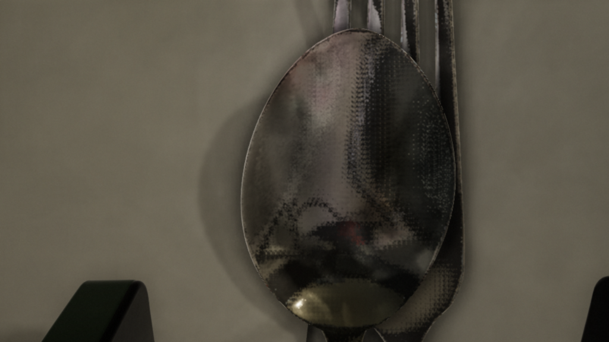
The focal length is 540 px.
**Question:** How far should the fingers shift up or down, in the wrist frame, to be in line with the silver spoon @ (335, 152)?
**Answer:** 13 mm up

**Question:** How far should the fingers shift up or down, in the wrist frame, to be in line with the spot at (574, 73)?
A: 24 mm down B: 24 mm up
**Answer:** B

**Question:** How far should the fingers shift up or down, in the wrist frame, to be in line with the spot at (418, 73)?
A: 28 mm down B: 28 mm up
**Answer:** B

